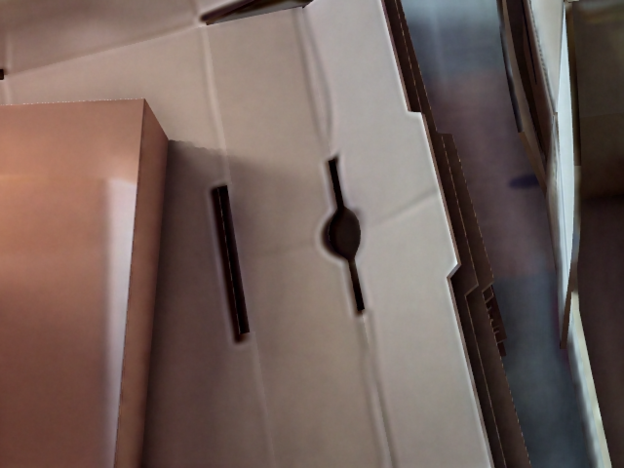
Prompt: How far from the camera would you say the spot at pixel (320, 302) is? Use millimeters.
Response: Approx. 336 mm.

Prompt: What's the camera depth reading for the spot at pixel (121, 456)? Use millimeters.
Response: Approx. 308 mm.

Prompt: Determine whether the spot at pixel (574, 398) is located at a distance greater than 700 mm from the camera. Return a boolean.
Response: False

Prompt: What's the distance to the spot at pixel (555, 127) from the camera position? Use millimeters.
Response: Approx. 327 mm.

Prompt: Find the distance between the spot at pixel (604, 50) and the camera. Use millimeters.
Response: Approx. 299 mm.

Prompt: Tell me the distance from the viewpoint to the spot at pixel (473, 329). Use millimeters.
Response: Approx. 322 mm.

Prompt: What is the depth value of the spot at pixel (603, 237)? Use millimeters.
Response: Approx. 368 mm.

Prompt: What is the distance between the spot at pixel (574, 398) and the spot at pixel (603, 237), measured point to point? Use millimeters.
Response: Approx. 52 mm.

